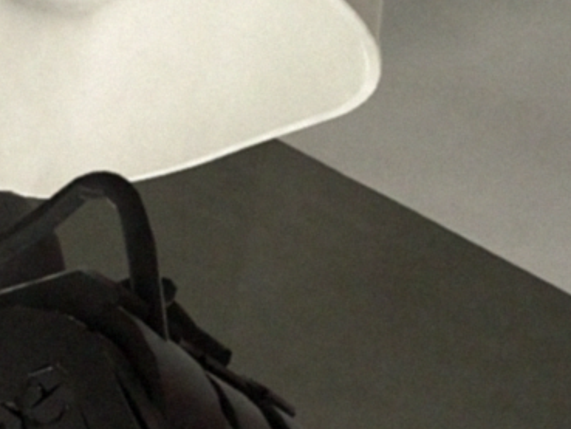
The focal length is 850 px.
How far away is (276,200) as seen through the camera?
2.420 ft

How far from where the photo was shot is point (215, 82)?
0.919ft

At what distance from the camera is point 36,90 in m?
0.400

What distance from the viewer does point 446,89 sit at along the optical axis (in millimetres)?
390

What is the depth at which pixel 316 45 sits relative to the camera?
9.01 inches

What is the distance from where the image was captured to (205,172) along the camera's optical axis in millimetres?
698

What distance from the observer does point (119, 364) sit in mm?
51

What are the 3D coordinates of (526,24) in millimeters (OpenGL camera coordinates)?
(95, 75, -320)

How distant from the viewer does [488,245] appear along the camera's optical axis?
598 millimetres

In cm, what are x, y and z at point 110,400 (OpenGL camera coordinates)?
(-1.0, -1.0, -4.9)

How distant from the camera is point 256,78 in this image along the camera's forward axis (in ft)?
0.838
